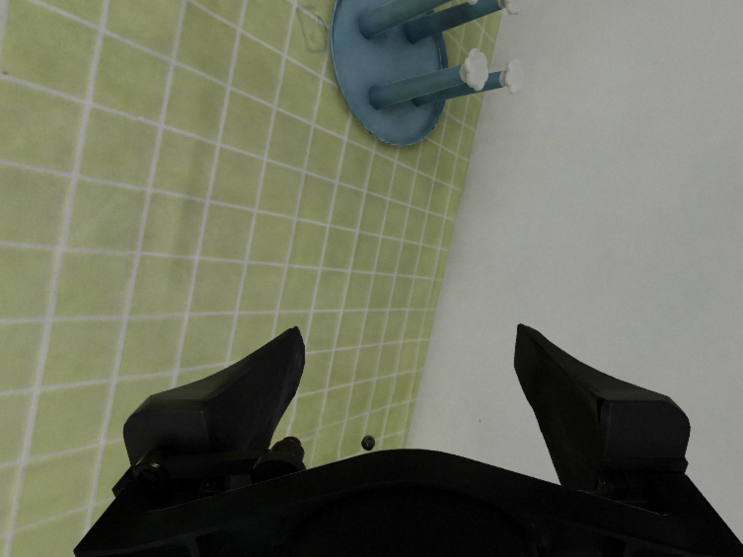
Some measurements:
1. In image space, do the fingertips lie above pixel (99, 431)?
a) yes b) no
a) yes
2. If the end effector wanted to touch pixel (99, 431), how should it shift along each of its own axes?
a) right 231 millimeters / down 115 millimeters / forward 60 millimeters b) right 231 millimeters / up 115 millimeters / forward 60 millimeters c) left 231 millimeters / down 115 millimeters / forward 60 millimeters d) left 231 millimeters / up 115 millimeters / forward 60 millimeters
c) left 231 millimeters / down 115 millimeters / forward 60 millimeters
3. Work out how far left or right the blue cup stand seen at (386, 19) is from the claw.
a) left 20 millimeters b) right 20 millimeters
a) left 20 millimeters
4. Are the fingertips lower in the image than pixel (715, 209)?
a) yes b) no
a) yes
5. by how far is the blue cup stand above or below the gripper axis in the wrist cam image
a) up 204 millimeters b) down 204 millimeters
a) up 204 millimeters
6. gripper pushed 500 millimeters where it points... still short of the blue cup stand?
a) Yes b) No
b) No
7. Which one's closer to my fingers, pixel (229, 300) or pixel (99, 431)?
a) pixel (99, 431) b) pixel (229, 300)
b) pixel (229, 300)
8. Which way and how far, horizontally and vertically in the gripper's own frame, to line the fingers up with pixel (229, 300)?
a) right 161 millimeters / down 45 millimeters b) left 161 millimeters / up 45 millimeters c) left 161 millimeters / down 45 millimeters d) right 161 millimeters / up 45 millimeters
c) left 161 millimeters / down 45 millimeters
